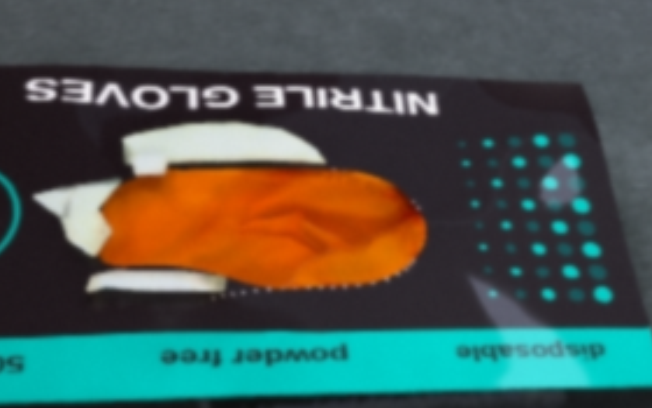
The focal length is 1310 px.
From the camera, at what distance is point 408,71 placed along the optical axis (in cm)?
54.4

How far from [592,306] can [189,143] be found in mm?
136

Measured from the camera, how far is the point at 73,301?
1.245ft

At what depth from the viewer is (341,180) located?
423 mm

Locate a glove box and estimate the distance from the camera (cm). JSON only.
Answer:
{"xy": [201, 255], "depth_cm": 40.0}

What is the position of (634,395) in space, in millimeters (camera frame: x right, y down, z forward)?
(92, 57, 384)

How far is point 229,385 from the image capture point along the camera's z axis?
0.366m

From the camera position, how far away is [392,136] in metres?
0.437

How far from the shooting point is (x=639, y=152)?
0.528 meters

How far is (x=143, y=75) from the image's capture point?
44.3 cm

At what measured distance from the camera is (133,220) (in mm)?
406

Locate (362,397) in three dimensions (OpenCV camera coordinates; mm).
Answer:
(10, 55, 371)

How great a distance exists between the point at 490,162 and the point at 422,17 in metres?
0.148
